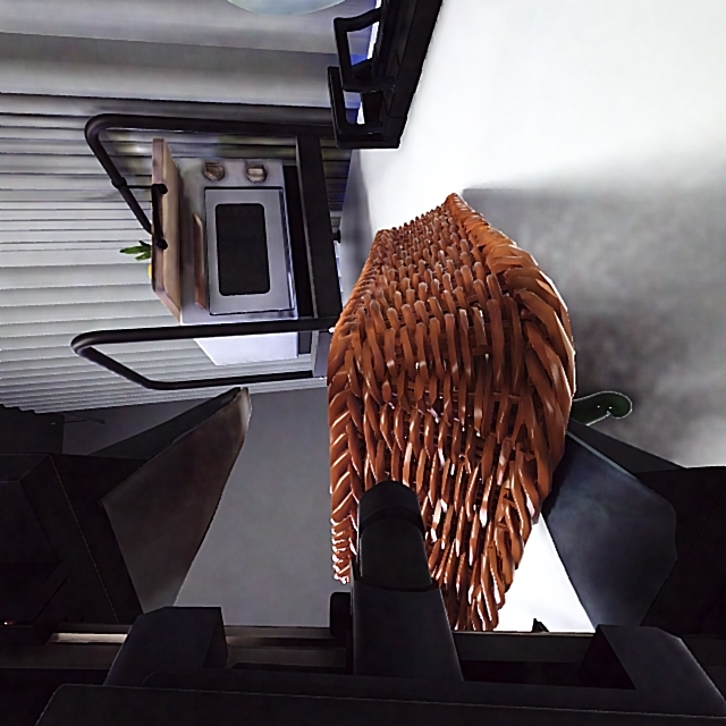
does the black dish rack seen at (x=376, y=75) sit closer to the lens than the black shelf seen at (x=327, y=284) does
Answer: Yep.
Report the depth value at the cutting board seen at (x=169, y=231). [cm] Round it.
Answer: 58
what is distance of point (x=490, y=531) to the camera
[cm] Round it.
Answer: 12
